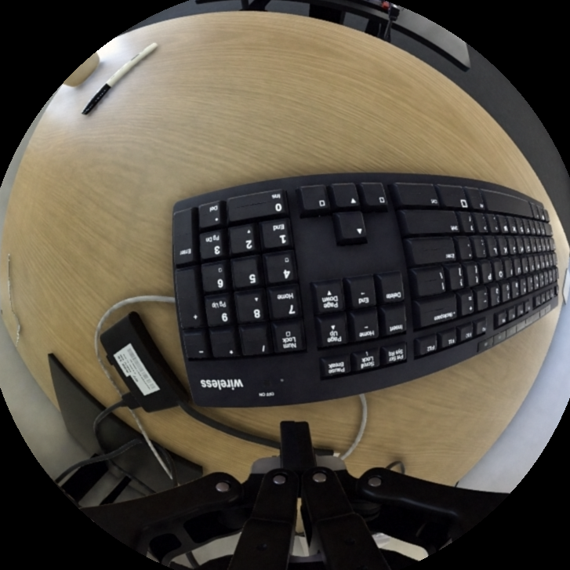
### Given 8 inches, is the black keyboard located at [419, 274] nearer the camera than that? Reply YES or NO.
YES

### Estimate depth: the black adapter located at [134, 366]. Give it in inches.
5.3

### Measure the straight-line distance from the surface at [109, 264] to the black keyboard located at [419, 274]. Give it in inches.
9.5

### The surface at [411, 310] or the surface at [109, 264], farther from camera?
surface at [109, 264]

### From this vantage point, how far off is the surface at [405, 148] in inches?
4.9

